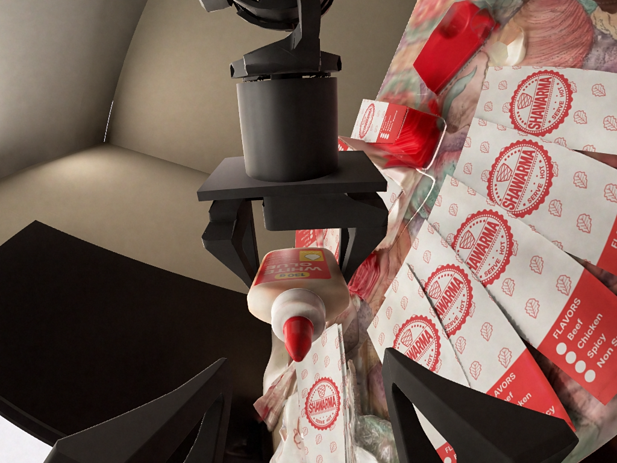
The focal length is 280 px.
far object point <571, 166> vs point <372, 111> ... point <372, 111>
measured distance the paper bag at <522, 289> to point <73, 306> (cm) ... 100.1
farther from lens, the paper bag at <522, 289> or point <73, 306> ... point <73, 306>
